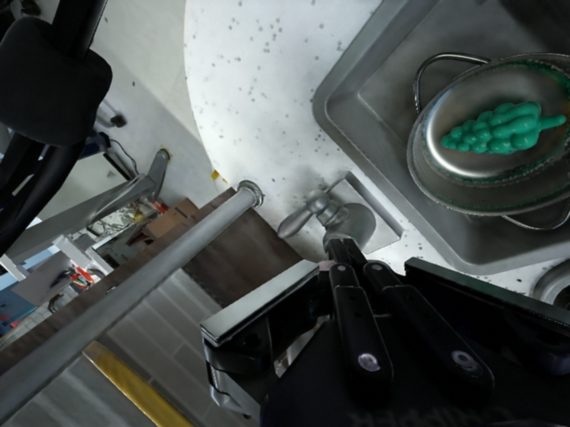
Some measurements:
What would it take, sideways and vertically, for the arm to point at pixel (512, 81)? Use centimetres.
right 16.0 and up 11.8
how much left or right till im lined up with pixel (259, 44)
Use centimetres.
left 6.5
For alignment with pixel (173, 244), what lateral step should the arm take? Use centimetres.
left 15.8
fingertips—the tap lever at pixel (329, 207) distance? Use centimetres. Just the number.
8.5
how far ahead of the gripper tips is pixel (512, 81) along its axis
Use centimetres. Just the number.
9.3
Along the approach axis only, how far from the fingertips to pixel (259, 44)? Use centimetres. Just the number.
12.9
To get pixel (259, 44) straight ahead of the gripper, up or down in its camera view?
up
How far must the end effector move forward until its tips are level with pixel (173, 244)? Use centimetres. Just the number.
8.8
